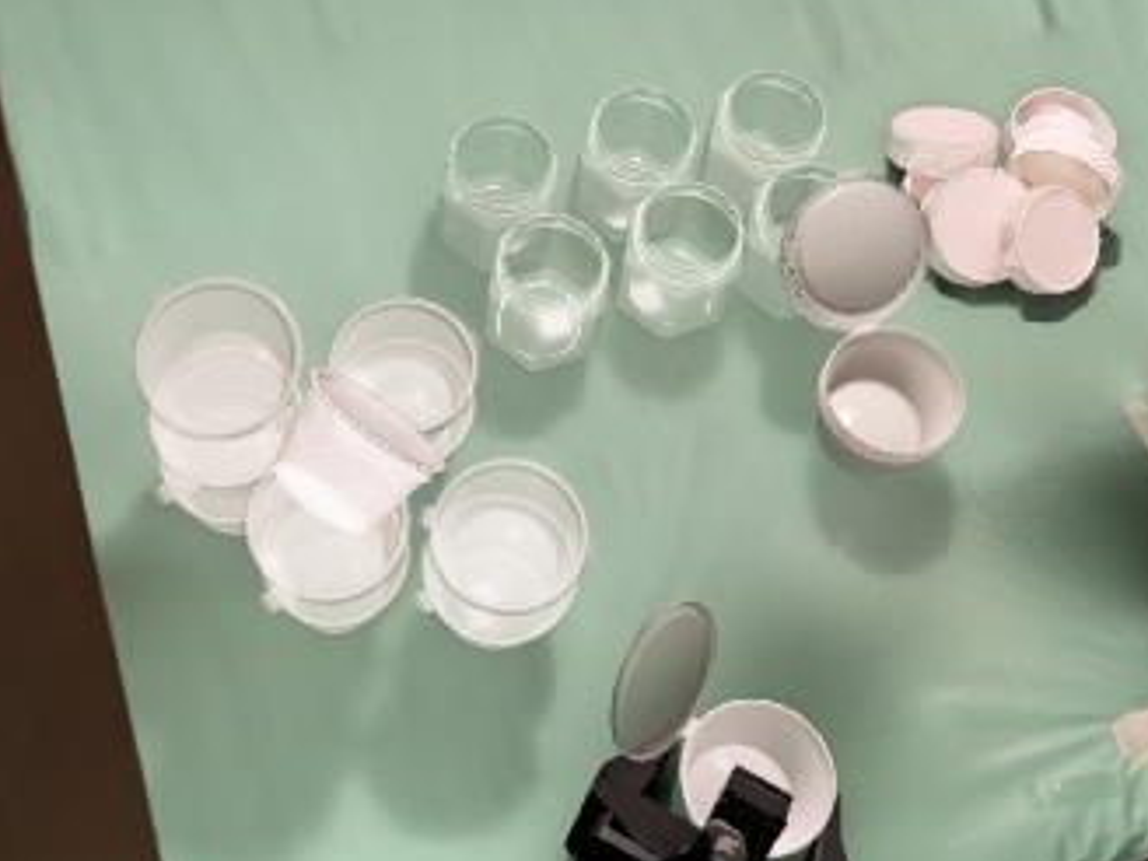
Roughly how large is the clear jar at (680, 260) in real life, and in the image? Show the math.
True span: about 8.0 cm
Opposite edges: (668, 335), (693, 182)
Span in pixels = sqrt((693 - 668)^2 + (335 - 182)^2) = 155 px
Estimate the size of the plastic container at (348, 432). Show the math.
True span: about 5.7 cm
Opposite edges: (297, 416), (403, 500)
Span in pixels = sqrt((403 - 297)^2 + (500 - 416)^2) = 135 px
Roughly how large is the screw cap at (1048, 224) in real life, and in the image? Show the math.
True span: about 5.6 cm
Opposite edges: (1048, 186), (1048, 293)
Span in pixels = 293 - 186 = 107 px
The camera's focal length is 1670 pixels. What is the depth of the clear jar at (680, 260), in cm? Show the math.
Depth = focal length * true span / span in pixels = 1670 * 8.0 / 155 = 86.2 cm
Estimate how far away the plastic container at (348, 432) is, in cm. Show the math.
Depth = focal length * true span / span in pixels = 1670 * 5.7 / 135 = 70.5 cm
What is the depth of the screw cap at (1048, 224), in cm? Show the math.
Depth = focal length * true span / span in pixels = 1670 * 5.6 / 107 = 87.4 cm
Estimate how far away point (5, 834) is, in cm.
130.0
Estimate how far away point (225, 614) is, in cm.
80.7
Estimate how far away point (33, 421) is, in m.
1.456
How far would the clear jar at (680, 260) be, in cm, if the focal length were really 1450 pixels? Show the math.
Depth = focal length * true span / span in pixels = 1450 * 8.0 / 155 = 74.8 cm
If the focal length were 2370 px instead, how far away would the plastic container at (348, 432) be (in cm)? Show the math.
Depth = focal length * true span / span in pixels = 2370 * 5.7 / 135 = 100.1 cm
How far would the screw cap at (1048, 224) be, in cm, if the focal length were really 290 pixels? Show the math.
Depth = focal length * true span / span in pixels = 290 * 5.6 / 107 = 15.2 cm
